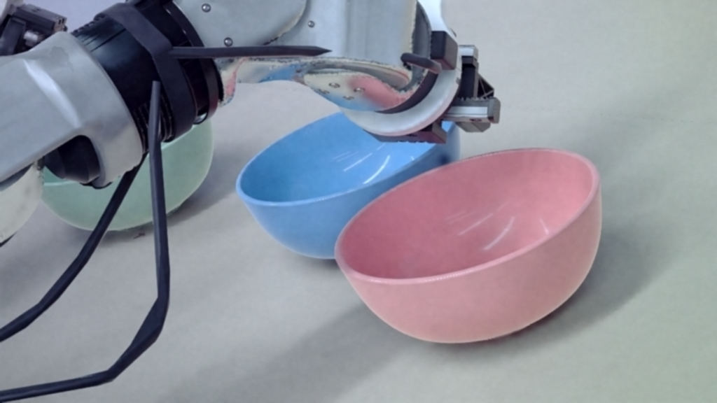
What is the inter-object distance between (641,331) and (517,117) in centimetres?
31.4

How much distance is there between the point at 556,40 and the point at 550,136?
180mm

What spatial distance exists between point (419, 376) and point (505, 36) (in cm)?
47.8

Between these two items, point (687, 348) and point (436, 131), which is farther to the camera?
point (436, 131)

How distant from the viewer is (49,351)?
0.895m

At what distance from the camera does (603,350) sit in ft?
2.272

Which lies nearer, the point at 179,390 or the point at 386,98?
the point at 386,98

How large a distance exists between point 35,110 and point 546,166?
0.283 metres

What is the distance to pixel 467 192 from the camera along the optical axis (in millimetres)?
800

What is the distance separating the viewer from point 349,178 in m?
0.933

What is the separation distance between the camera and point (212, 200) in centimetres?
103.5

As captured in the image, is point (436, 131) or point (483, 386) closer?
point (483, 386)

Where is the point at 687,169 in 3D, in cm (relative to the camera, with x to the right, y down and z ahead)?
(18.1, -1.7, 83.6)

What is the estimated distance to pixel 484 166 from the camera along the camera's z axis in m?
0.794

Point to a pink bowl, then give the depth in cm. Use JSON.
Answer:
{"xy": [469, 234], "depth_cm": 80.0}

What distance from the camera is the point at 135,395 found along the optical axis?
80.6 centimetres

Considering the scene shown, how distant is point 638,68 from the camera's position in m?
0.999

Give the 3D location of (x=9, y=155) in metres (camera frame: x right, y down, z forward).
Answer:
(-0.136, -0.018, 0.593)
